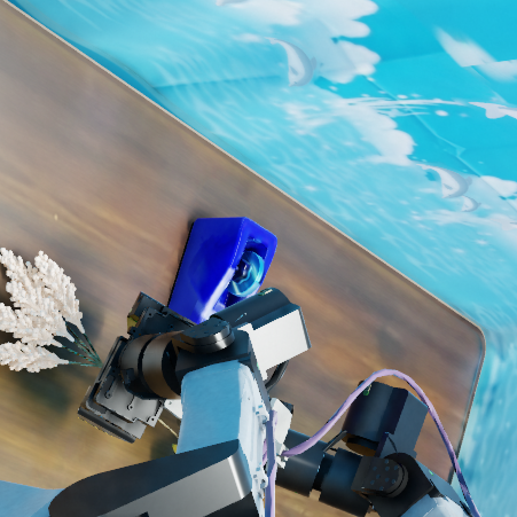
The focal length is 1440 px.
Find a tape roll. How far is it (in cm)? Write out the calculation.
Pixel: (245, 268)
Opposite edges: (237, 296), (257, 255)
Size in pixels = √((257 − 237)² + (296 − 255)²) = 46 px
True size ≈ 4.5 cm
Depth = focal length × true size ÷ size in pixels = 1440 × 4.5 ÷ 46 = 140.9 cm
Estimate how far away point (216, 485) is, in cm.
87.8
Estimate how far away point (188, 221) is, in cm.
146.4
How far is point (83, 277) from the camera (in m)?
1.375
